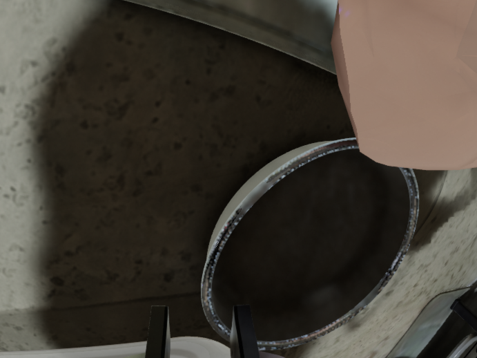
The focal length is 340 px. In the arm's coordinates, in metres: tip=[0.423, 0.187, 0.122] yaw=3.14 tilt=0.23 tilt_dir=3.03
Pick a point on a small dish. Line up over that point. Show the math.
Small dish: pixel (304, 202)
Going straight down, the gripper lands at: (181, 263)
Offset right in the picture ≈ 0.067 m
Offset up in the picture ≈ 0.028 m
Picture right, in the arm's axes = (cos(yaw), sin(yaw)) = (cos(3.14), sin(3.14)) = (-1.000, 0.002)
Picture up, in the arm's axes = (-sin(yaw), cos(yaw)) = (-0.002, -1.000)
Move = offset right × picture right + offset up × picture up = 0.067 × (-1.000, 0.002) + 0.028 × (-0.002, -1.000) = (-0.067, -0.028) m
Goal = tip + move = (0.423, 0.187) + (-0.067, -0.028) = (0.356, 0.159) m
Length of the move = √((-0.067)² + (-0.028)²) = 0.073 m
Lined up to begin with (within 0.02 m)? 0.073 ≥ 0.02, so no
